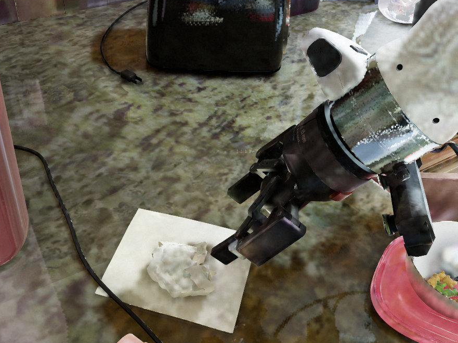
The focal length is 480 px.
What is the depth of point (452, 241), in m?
0.56
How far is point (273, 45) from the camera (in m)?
0.84
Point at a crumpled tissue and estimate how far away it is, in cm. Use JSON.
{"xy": [169, 256], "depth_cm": 53.2}
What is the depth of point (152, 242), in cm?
58.7
